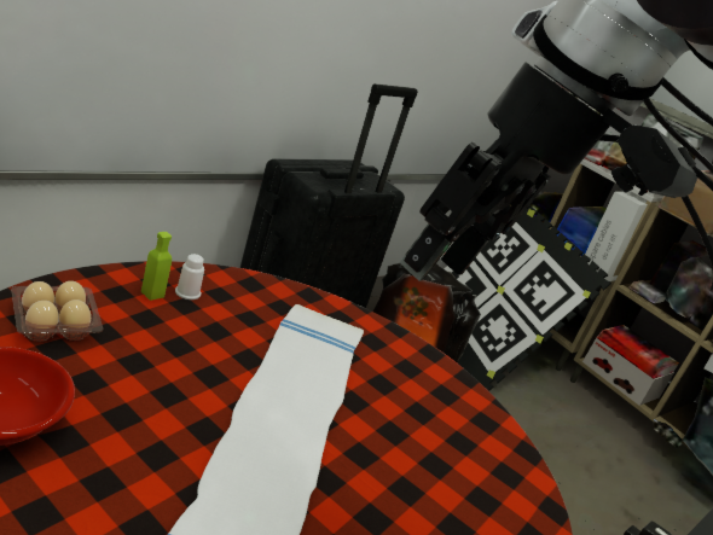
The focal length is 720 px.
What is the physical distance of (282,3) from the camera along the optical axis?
6.674 ft

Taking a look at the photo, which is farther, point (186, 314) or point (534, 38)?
point (186, 314)

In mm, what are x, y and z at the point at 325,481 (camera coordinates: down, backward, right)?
(281, -948, -41)

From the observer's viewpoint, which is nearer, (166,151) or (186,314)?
(186,314)

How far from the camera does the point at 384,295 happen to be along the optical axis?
244.3 cm

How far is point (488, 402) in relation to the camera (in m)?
1.229

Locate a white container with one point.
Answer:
[189, 286]

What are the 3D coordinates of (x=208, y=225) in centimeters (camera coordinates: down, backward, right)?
(-13.6, -231.0, -47.5)

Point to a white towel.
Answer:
[267, 504]

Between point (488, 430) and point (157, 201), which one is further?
point (157, 201)

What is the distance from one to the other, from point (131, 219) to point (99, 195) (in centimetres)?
13.3

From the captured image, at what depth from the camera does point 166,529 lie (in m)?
0.807

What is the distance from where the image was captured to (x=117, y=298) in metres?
1.168

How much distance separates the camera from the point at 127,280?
1.223 meters

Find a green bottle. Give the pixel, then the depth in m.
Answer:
(155, 259), 1.160 m

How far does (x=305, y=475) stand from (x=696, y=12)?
0.747 m

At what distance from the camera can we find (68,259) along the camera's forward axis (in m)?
2.069

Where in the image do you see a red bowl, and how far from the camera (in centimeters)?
(6, 376), 90.8 centimeters

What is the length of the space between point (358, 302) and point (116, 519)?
1.704m

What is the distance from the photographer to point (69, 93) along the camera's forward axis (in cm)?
180.9

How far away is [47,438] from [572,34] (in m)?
0.743
